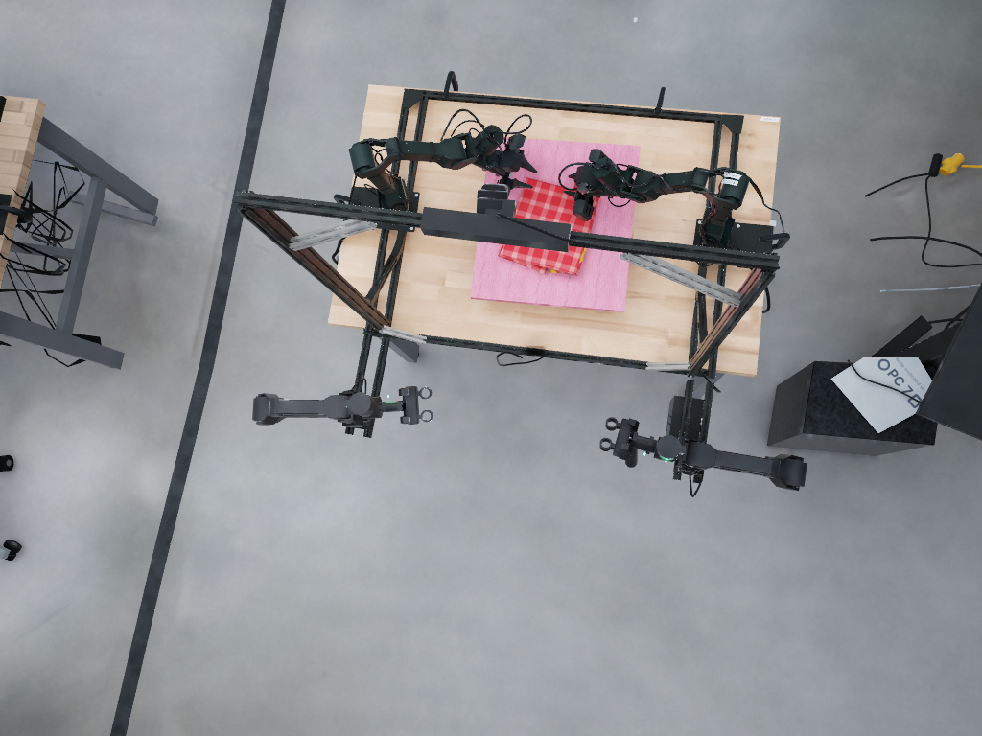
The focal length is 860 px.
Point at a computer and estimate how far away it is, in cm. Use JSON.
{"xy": [805, 402], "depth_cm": 270.6}
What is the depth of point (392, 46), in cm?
362.8
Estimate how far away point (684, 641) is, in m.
3.118
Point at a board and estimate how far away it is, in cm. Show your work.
Pixel: (488, 275)
Opposite edges: (473, 268), (626, 282)
Size in pixels = √((626 - 473)² + (282 - 268)²) = 154 px
True size ≈ 42.3 cm
Depth = focal length × true size / size in pixels = 860 × 42.3 / 154 = 236.2 cm
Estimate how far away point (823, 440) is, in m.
2.797
